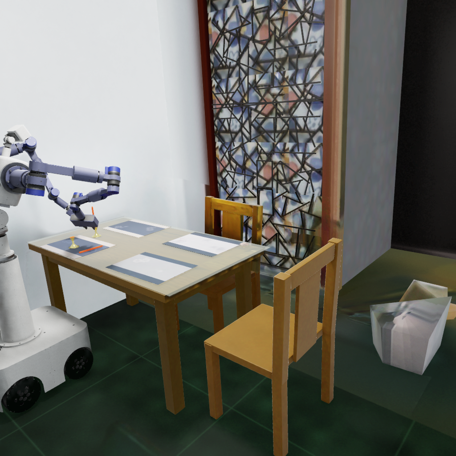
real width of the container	0.43 meters
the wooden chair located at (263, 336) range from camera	2.02 meters
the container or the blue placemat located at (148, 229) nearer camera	the container
